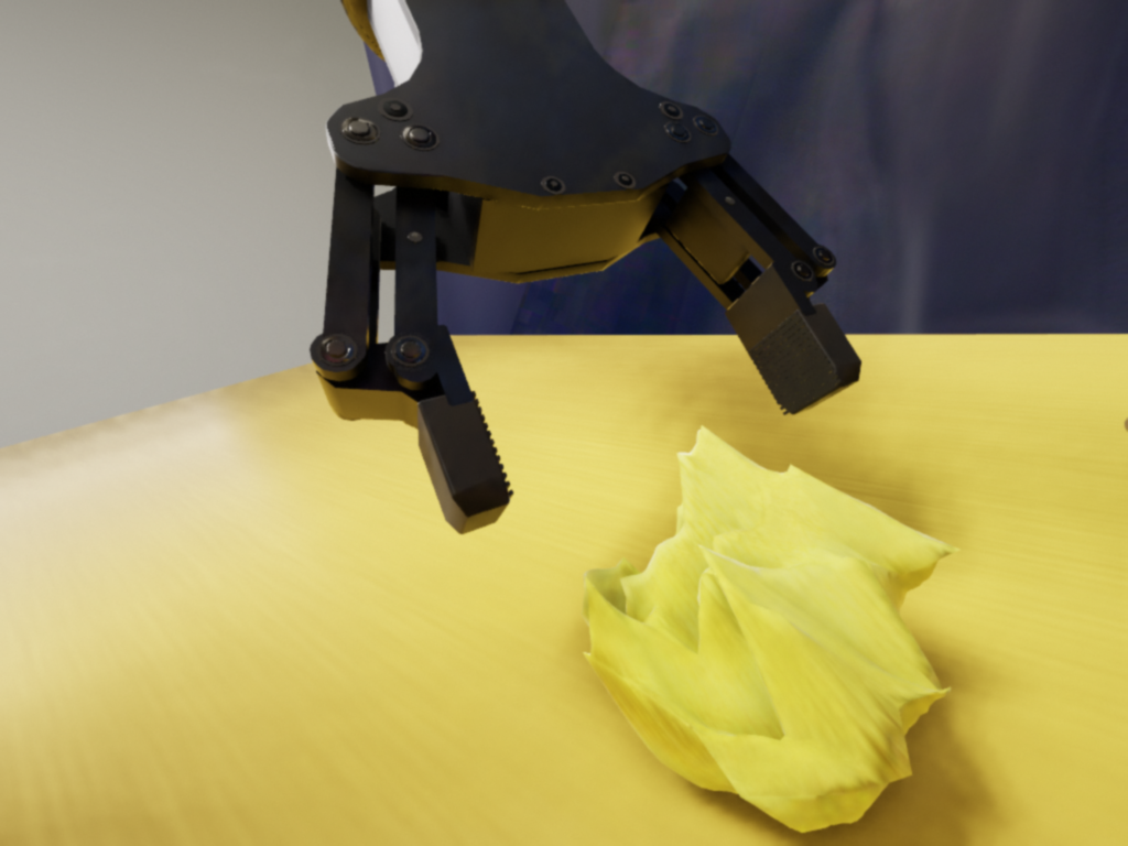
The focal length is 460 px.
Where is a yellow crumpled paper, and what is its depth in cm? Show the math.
Pixel: (722, 690)
Edges: (693, 783), (840, 491)
Span in pixels = sqrt((840 - 693)^2 + (783 - 491)^2) = 327 px
Real span: about 5.2 cm
Distance = focal length * real span / span in pixels = 460 * 5.2 / 327 = 7.3 cm
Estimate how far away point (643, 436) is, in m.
0.220
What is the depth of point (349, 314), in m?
0.072
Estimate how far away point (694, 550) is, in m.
0.083
